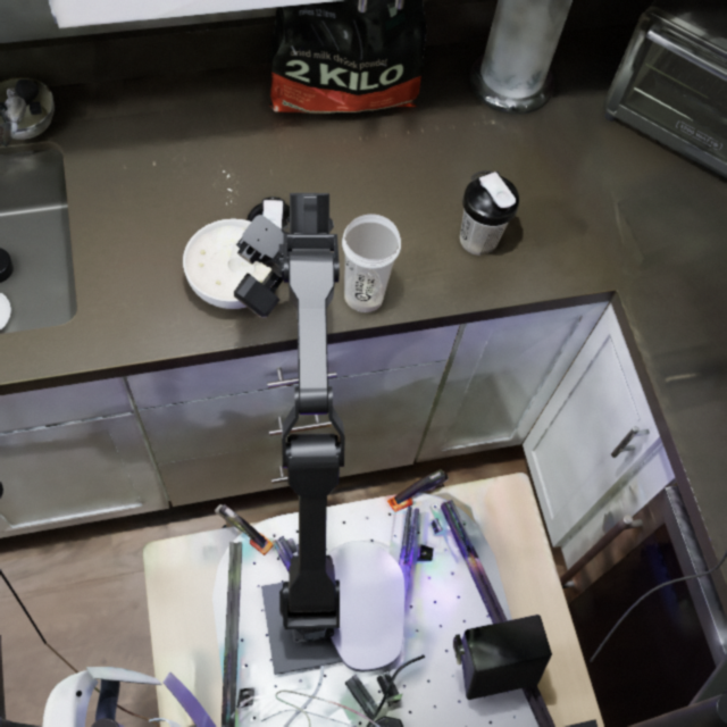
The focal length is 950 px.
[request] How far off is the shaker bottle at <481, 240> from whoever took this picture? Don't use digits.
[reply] one hundred sixty-eight centimetres
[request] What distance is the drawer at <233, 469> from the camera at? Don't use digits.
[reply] two hundred sixteen centimetres
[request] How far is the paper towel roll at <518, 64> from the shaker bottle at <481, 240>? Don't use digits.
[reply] thirty-seven centimetres
